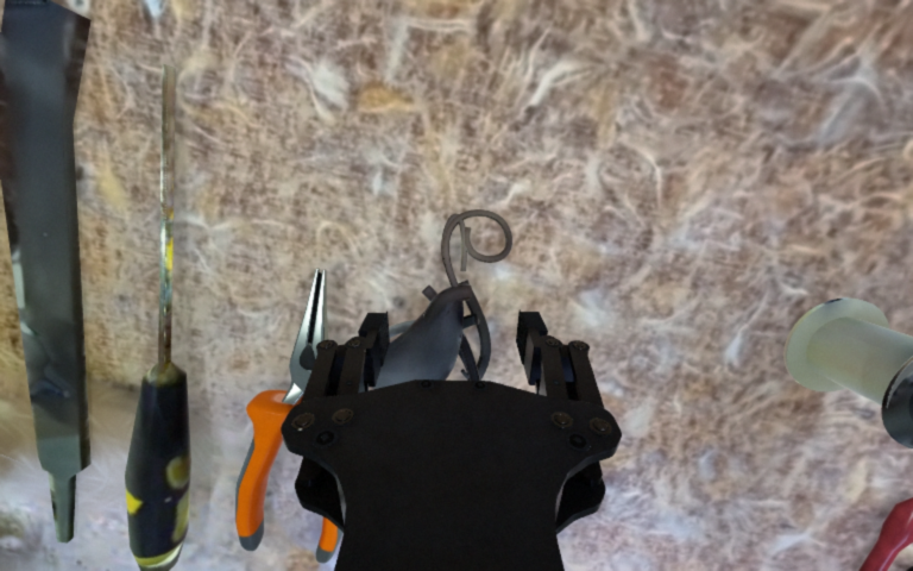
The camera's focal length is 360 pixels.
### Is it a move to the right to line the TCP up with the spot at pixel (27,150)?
no

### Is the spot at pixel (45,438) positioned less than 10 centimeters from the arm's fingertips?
no

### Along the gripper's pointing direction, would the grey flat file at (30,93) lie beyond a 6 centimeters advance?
no

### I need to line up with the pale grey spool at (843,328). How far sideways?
right: 19.3 centimeters

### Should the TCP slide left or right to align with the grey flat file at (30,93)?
left

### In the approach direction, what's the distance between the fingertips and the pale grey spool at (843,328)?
1.0 centimeters

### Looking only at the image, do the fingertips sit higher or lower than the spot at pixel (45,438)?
higher

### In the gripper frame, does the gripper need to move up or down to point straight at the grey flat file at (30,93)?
up

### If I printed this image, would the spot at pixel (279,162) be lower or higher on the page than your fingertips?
higher

